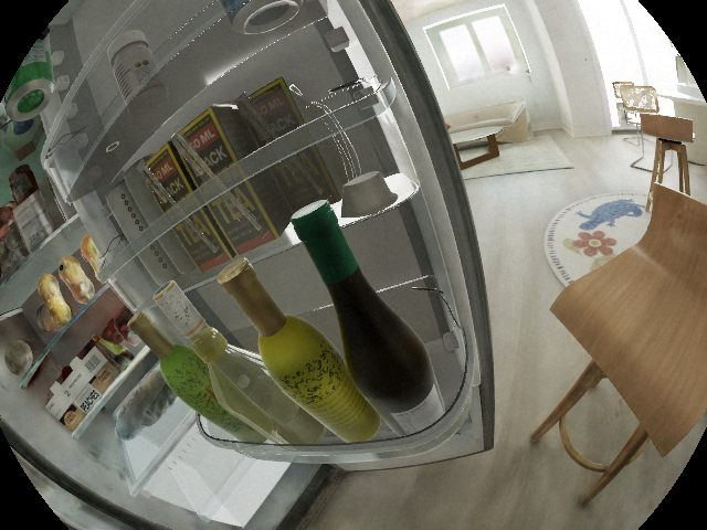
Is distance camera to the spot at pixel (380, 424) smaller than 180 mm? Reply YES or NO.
NO.

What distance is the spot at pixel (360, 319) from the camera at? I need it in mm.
188

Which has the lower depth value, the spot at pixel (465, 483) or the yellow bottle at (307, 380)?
yellow bottle at (307, 380)

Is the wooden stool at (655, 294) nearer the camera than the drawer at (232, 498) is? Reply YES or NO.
YES.

